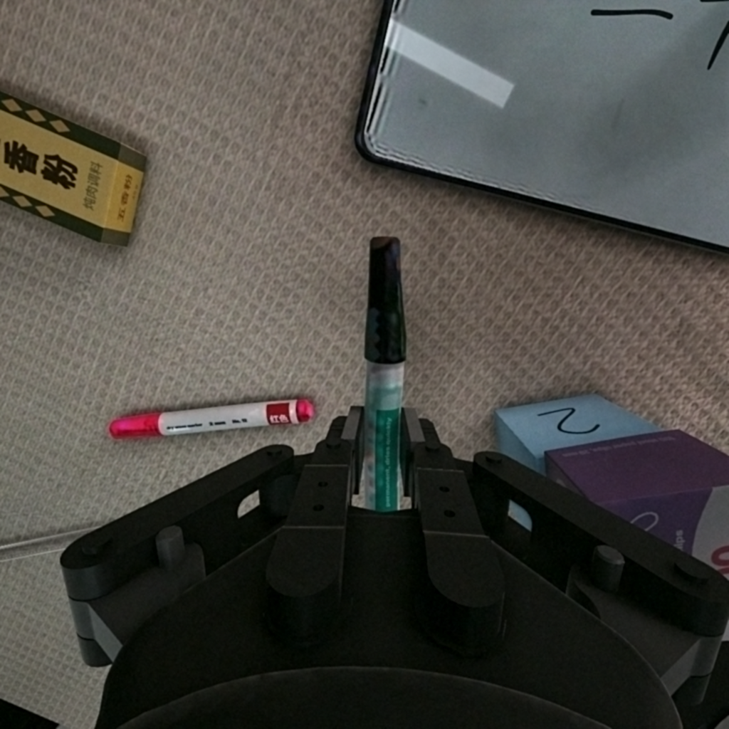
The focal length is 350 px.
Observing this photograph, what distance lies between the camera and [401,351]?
13.8 centimetres

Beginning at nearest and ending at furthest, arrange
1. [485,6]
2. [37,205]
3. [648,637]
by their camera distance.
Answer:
[648,637], [485,6], [37,205]

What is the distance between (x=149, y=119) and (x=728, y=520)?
1.149 ft

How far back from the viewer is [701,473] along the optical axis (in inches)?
5.37

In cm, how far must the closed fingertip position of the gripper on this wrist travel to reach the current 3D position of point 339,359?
9.7

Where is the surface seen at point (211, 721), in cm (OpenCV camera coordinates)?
(-1.1, 2.5, 2.4)

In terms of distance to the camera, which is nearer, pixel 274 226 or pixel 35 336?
pixel 274 226

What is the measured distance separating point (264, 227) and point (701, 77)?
0.845 feet

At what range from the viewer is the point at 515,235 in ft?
0.71

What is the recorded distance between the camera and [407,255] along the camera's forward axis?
0.22 m

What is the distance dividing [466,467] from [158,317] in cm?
22.8

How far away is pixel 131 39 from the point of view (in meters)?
0.20

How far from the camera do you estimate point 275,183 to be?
0.22 meters

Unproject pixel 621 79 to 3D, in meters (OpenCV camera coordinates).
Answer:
(0.140, -0.156, 0.189)

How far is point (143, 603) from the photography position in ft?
0.22

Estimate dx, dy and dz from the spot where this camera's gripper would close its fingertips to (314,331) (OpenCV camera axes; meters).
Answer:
(-0.042, -0.053, 0.084)

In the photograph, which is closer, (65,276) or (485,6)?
(485,6)

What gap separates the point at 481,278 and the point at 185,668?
223 millimetres

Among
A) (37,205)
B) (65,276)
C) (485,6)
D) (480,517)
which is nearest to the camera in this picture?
(480,517)

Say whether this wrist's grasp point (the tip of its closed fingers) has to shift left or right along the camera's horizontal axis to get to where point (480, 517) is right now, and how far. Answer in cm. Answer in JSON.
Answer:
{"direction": "right", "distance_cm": 2.8}

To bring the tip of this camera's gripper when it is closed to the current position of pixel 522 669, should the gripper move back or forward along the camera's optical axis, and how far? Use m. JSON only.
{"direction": "back", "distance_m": 0.103}

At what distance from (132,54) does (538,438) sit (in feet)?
1.06

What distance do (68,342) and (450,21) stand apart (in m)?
0.32

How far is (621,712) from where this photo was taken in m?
0.04

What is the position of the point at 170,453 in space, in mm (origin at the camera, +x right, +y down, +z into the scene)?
(-148, 68, 265)

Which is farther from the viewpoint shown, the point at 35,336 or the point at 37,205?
the point at 35,336

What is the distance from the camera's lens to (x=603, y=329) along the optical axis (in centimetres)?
22.6
